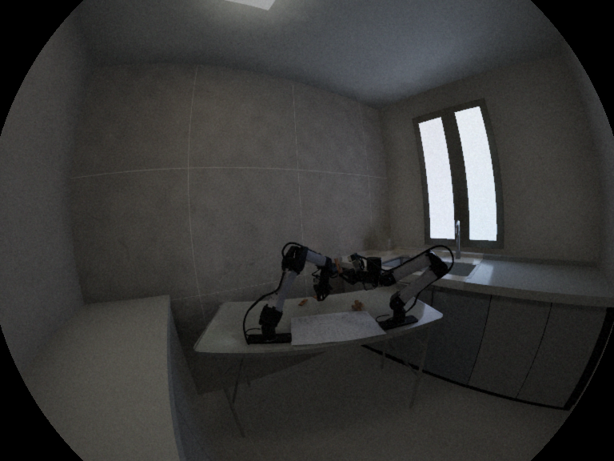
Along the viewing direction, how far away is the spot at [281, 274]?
around 98.9 cm
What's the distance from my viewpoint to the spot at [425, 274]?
around 87.8 cm
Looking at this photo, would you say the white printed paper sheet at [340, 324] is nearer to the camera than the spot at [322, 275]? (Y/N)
Y
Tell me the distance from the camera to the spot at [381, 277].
around 93.7 cm
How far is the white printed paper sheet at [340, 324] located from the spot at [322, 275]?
around 28.5 cm
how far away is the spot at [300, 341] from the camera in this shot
around 88.5 cm
